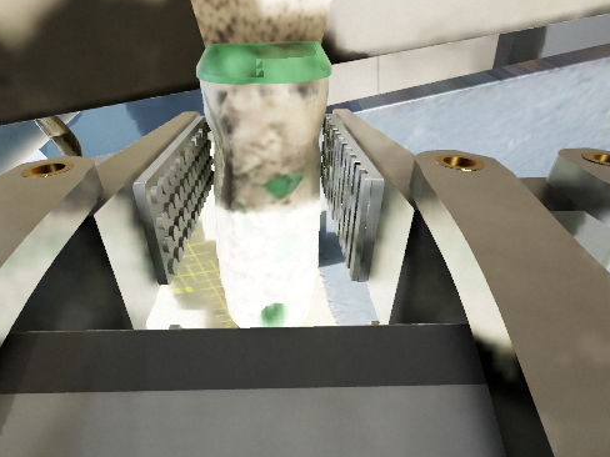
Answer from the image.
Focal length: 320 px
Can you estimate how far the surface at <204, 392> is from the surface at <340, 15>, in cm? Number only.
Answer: 14.0
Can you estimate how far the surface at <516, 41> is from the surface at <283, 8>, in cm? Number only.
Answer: 100.7
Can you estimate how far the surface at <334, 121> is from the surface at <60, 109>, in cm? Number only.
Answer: 12.9
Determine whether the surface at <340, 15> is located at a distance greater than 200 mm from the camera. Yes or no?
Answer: No.
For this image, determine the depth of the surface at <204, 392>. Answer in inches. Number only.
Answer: 0.8
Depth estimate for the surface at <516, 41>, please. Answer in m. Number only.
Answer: 0.838
